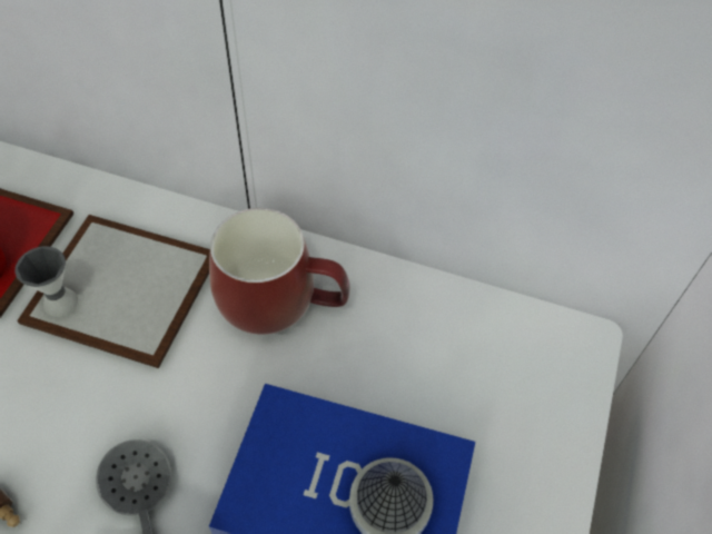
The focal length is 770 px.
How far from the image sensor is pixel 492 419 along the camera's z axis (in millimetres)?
658

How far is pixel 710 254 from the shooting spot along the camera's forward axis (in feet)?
2.012

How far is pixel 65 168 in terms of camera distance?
80.7cm

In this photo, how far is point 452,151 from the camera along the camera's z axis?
0.615m

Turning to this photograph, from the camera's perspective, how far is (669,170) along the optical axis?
559mm

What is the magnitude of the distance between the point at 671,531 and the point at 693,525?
0.136 feet

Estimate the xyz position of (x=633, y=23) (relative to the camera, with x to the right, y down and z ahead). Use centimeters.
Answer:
(17.2, -15.0, 47.6)

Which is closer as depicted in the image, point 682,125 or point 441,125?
point 682,125

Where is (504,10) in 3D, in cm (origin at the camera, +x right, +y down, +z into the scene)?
(9.6, -16.6, 49.9)

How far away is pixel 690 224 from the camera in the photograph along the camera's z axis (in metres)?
0.594

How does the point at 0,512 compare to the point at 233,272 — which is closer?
the point at 0,512

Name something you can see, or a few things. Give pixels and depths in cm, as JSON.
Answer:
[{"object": "strainer", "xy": [137, 482], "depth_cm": 61.5}, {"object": "white jigger", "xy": [51, 260], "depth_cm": 67.4}, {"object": "white mat", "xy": [138, 313], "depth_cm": 70.3}, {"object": "dark red mug", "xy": [263, 264], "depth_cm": 73.6}, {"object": "sieve basket", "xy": [389, 491], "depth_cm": 52.0}]

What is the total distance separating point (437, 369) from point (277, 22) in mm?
323

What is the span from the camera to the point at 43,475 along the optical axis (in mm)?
622

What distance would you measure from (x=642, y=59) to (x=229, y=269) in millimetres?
403

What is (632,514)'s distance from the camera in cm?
62.5

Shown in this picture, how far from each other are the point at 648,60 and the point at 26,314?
21.94 inches
